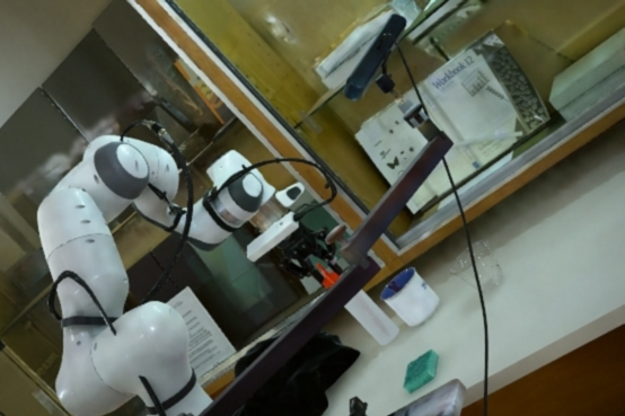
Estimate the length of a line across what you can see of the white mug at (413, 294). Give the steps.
Real size ~ 8.8 cm
Opposite edges: (396, 312), (425, 282)
Size in pixels = sqrt((425 - 396)**2 + (312 - 282)**2) = 42 px
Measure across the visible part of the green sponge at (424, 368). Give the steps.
Real size ~ 7.7 cm
Opposite edges: (404, 382), (437, 360)
Size in pixels = sqrt((437 - 404)**2 + (382 - 360)**2) = 40 px
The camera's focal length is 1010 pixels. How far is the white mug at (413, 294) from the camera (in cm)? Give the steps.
Distance from the camera = focal length * real size / size in pixels = 1010 * 8.8 / 42 = 211.6 cm
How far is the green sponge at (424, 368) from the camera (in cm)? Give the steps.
Distance from the camera = focal length * real size / size in pixels = 1010 * 7.7 / 40 = 194.4 cm
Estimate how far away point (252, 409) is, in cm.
223.5
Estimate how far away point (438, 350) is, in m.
1.949
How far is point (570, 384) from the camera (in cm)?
260.6
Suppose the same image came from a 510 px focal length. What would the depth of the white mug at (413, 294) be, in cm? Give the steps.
Distance from the camera = focal length * real size / size in pixels = 510 * 8.8 / 42 = 106.9 cm
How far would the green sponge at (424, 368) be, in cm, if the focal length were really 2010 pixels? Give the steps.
Distance from the camera = focal length * real size / size in pixels = 2010 * 7.7 / 40 = 386.9 cm
